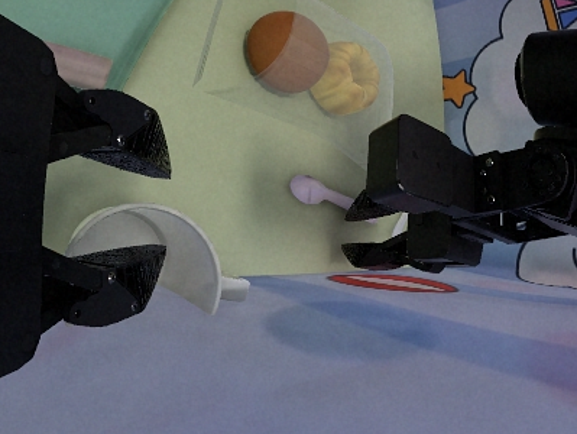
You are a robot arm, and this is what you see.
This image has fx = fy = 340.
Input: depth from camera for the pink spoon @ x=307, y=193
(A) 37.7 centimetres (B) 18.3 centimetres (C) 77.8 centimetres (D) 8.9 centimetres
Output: A
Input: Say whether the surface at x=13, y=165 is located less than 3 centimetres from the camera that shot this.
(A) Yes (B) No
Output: B
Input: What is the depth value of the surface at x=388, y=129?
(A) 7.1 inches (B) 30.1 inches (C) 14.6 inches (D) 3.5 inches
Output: A
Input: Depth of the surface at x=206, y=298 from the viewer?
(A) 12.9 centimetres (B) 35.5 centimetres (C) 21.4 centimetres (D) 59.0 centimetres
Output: C
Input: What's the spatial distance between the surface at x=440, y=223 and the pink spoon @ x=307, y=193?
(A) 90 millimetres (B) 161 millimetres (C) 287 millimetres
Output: B
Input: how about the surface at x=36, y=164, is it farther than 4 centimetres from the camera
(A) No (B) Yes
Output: B
